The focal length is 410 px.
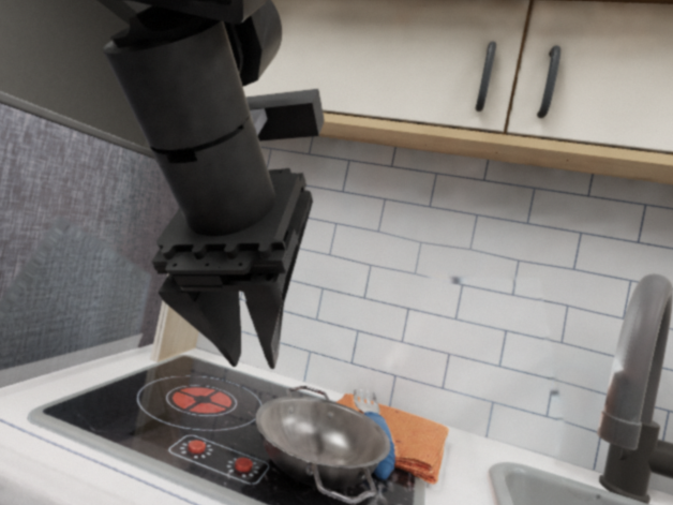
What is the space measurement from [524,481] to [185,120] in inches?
15.53

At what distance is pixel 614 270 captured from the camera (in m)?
0.42

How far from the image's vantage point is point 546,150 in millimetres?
375

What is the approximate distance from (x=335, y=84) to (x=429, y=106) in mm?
97

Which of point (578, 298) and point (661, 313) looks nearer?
point (661, 313)

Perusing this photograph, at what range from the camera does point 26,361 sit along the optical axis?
429 millimetres

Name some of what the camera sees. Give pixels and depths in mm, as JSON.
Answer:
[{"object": "round metal pan", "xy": [289, 433], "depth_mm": 330}, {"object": "orange cloth", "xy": [407, 430], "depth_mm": 383}, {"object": "cupboard door", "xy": [576, 97], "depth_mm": 368}]

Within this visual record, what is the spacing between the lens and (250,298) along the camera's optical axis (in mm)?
234

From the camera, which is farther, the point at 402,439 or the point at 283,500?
the point at 402,439

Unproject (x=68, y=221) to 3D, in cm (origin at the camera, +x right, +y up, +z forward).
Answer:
(-29.2, 3.4, 43.8)

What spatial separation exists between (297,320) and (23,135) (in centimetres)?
33.0

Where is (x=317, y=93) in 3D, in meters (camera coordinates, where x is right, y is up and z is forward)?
(-0.014, 0.114, 0.293)

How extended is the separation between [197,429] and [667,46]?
19.46 inches

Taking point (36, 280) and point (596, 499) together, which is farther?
point (36, 280)

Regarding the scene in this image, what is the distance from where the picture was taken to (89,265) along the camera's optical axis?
48.1 cm

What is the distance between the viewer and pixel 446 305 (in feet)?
1.48

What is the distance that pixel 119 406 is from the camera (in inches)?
12.85

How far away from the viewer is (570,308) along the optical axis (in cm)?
42.4
